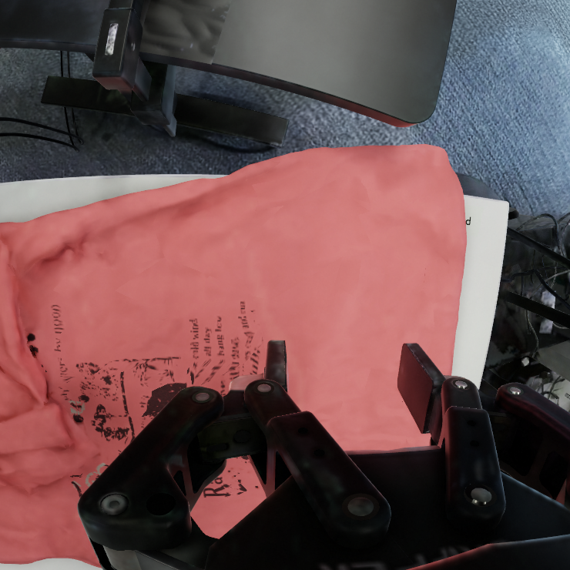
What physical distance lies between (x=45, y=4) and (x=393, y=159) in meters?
0.260

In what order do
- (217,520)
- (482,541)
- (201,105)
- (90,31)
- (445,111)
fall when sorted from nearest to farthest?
(482,541)
(90,31)
(217,520)
(201,105)
(445,111)

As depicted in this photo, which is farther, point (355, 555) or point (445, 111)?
point (445, 111)

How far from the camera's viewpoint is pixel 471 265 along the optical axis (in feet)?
0.999

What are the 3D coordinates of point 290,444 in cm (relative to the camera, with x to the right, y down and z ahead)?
(0.1, 3.6, 8.6)

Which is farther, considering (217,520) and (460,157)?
(460,157)

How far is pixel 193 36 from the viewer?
0.198 metres

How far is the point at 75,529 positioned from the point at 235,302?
0.917 feet

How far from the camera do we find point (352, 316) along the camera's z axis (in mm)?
294

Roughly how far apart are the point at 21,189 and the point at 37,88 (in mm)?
873

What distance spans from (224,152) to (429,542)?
98.1 cm

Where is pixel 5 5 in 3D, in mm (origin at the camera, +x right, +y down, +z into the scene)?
(-177, -180, 170)

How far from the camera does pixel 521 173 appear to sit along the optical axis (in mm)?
1070

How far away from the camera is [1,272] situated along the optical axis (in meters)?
0.243

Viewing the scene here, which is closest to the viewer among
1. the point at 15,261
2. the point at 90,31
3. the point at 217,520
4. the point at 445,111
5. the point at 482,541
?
the point at 482,541

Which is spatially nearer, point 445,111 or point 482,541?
point 482,541

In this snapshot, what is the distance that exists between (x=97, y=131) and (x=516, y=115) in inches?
46.87

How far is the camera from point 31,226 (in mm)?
244

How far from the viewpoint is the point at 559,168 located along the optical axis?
3.559 ft

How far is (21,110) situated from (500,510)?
1.188m

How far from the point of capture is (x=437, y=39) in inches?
8.59

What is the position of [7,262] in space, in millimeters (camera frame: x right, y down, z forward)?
(-200, -18, 244)

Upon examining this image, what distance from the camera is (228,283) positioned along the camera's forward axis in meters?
0.276
